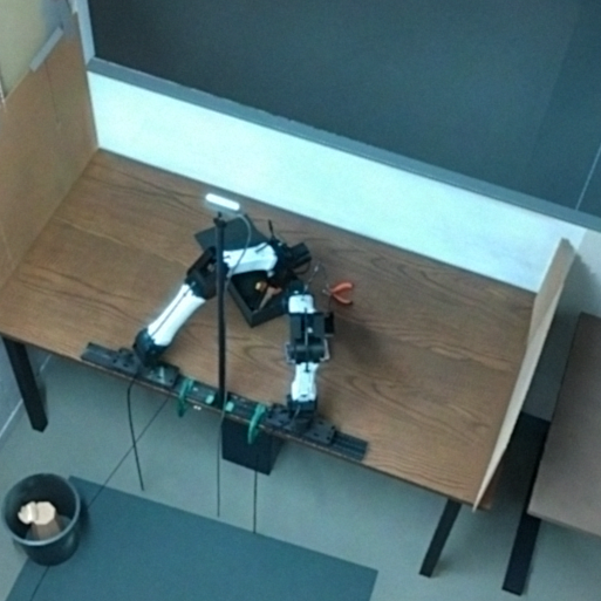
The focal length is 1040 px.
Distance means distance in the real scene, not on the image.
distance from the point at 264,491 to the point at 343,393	0.77 metres
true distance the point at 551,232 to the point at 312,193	0.80 metres
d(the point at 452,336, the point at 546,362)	0.58 metres
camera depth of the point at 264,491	3.78 metres
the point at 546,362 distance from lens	3.71 metres
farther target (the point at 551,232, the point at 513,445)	the point at 513,445
